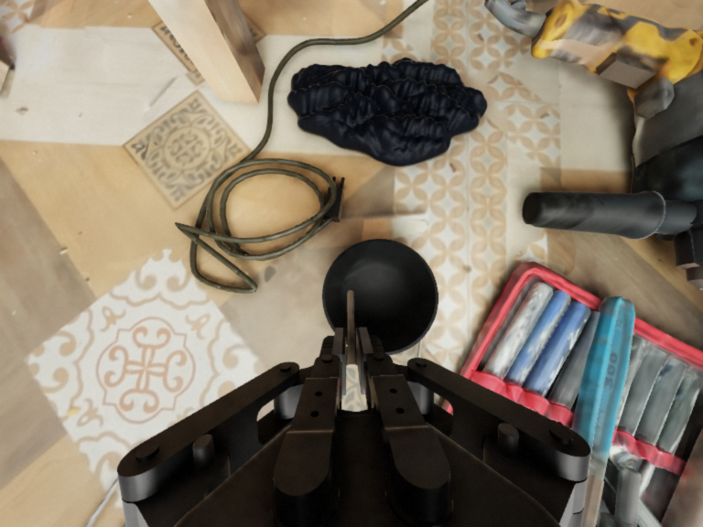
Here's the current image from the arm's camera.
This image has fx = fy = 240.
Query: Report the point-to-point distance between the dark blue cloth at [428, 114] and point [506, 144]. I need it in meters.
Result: The distance from the dark blue cloth at [428, 114] to point [506, 144] is 0.098 m.
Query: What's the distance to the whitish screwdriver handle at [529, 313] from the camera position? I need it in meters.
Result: In this image, the depth of the whitish screwdriver handle at [529, 313] is roughly 0.228 m.
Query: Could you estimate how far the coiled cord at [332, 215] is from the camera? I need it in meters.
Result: The distance between the lens and the coiled cord at [332, 215] is 0.248 m.
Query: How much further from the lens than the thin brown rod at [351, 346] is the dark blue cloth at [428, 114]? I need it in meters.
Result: The dark blue cloth at [428, 114] is more remote from the camera than the thin brown rod at [351, 346] by 0.104 m.
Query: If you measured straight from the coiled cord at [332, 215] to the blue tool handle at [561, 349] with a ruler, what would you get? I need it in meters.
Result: The straight-line distance between the coiled cord at [332, 215] and the blue tool handle at [561, 349] is 0.256 m.
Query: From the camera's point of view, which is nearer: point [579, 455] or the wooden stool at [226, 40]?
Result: Between point [579, 455] and the wooden stool at [226, 40], the lens is nearest to point [579, 455].
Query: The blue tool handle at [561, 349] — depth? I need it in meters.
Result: Along the camera's viewing axis, the blue tool handle at [561, 349] is 0.223 m out.
